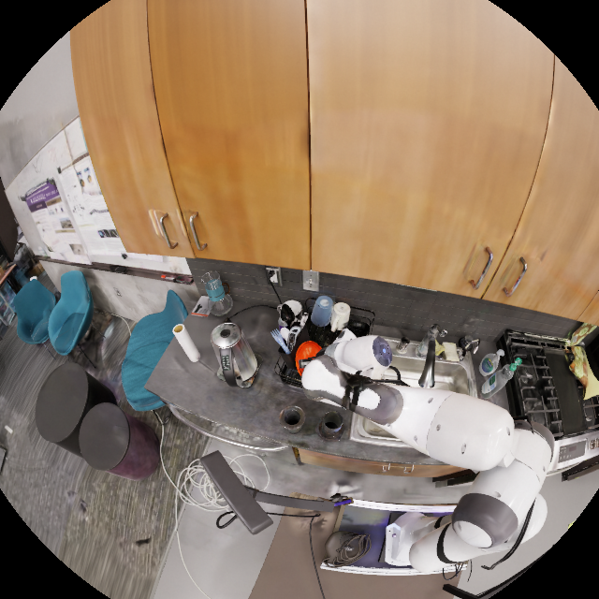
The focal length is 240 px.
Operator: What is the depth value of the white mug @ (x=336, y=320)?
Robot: 97.3 cm
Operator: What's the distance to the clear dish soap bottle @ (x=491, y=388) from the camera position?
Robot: 73.1 cm
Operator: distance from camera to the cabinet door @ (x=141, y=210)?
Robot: 57.9 cm
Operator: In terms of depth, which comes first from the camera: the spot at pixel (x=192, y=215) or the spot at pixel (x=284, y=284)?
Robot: The spot at pixel (x=192, y=215)
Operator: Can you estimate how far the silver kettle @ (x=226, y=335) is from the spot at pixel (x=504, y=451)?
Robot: 79.3 cm
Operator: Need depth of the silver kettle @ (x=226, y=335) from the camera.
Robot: 79.2 cm
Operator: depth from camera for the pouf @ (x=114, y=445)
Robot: 101.6 cm
